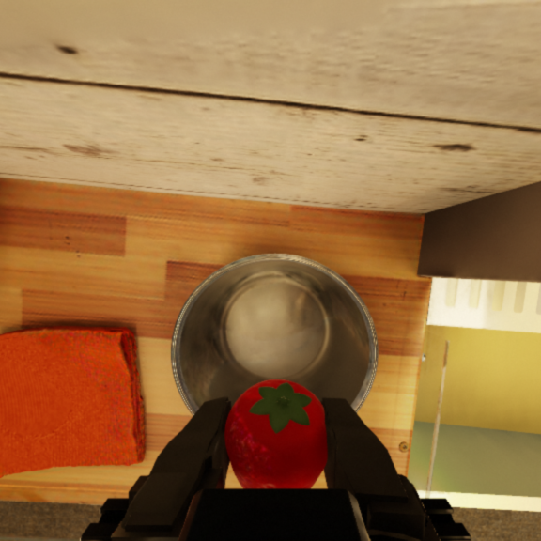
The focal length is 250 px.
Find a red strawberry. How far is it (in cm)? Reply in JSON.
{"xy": [275, 449], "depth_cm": 8.2}
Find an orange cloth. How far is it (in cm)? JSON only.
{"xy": [51, 417], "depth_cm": 17.8}
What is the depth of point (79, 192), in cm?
17.6
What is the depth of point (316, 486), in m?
0.195
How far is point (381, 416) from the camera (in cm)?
19.3
